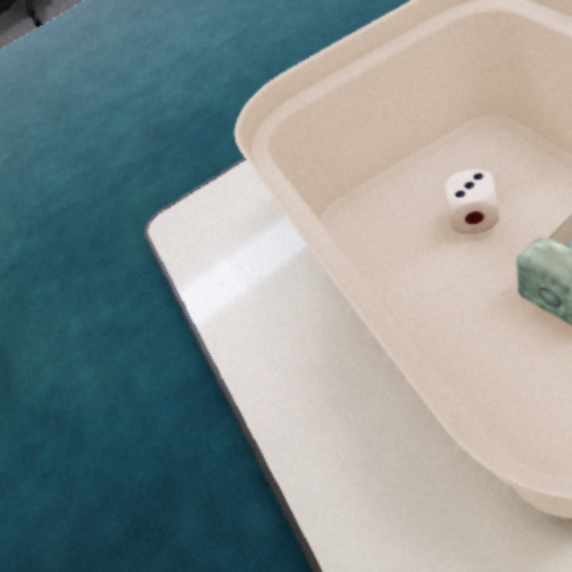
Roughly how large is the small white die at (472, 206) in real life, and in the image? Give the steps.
Real size ≈ 2.3 cm
Edge pixels: (467, 170), (477, 233)
Apparent size = sqrt((477 - 467)^2 + (233 - 170)^2) = 64 px
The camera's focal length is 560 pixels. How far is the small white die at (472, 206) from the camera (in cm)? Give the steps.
Depth = focal length * real size / apparent size = 560 * 2.3 / 64 = 20.1 cm
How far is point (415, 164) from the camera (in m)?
0.24
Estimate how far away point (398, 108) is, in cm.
22.6
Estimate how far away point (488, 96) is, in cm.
23.6
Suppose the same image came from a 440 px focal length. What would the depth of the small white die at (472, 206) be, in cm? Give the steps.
Depth = focal length * real size / apparent size = 440 * 2.3 / 64 = 15.8 cm
